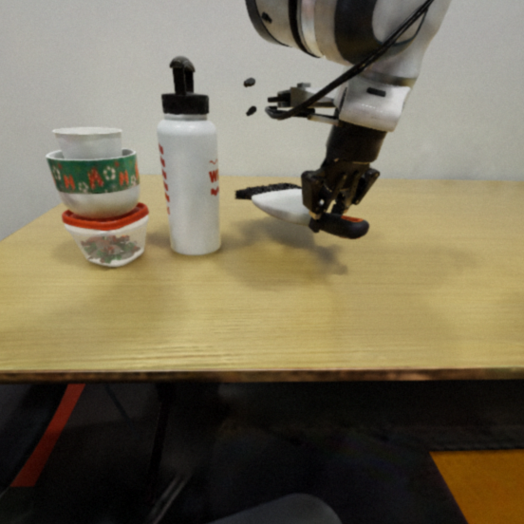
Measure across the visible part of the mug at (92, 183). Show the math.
Physical size ~ 8.3 cm
Edge pixels: (92, 159), (94, 218)
Apparent size = sqrt((94 - 92)**2 + (218 - 159)**2) = 59 px
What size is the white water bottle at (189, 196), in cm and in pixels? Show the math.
Physical size ~ 21.3 cm
Edge pixels: (186, 114), (192, 256)
Apparent size = sqrt((192 - 186)**2 + (256 - 114)**2) = 142 px
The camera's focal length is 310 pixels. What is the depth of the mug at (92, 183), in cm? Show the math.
Depth = focal length * physical size / apparent size = 310 * 8.3 / 59 = 43.6 cm
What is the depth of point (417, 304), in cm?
43.9
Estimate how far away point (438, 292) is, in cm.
46.7
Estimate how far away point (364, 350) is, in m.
0.356
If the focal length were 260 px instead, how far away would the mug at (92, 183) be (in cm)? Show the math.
Depth = focal length * physical size / apparent size = 260 * 8.3 / 59 = 36.6 cm
